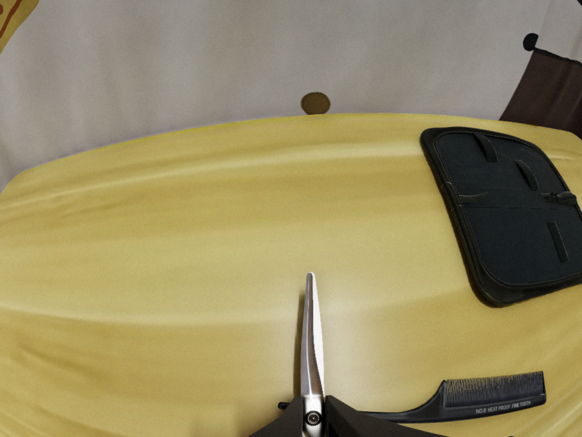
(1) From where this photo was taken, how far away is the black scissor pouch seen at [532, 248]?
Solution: 169 mm
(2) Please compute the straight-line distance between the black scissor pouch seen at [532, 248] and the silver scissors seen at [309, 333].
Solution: 209 mm
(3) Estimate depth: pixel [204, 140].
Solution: 248 mm
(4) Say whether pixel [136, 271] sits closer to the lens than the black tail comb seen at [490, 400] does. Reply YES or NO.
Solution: NO
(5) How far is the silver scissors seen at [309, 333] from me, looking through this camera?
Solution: 122 mm
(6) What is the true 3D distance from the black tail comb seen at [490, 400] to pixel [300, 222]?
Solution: 188 mm
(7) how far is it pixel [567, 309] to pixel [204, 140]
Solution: 382 mm
